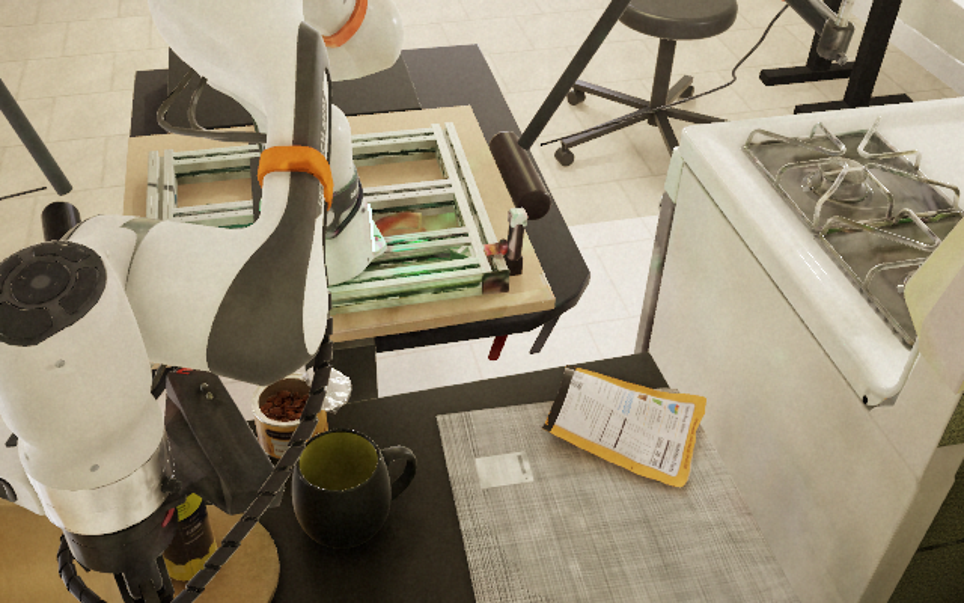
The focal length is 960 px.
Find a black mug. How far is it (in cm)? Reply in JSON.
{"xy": [338, 475], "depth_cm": 107.5}
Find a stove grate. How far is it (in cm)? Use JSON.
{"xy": [916, 168], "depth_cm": 133.5}
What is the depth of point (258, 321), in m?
0.588
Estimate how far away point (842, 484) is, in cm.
109.2
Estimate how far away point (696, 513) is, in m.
1.083
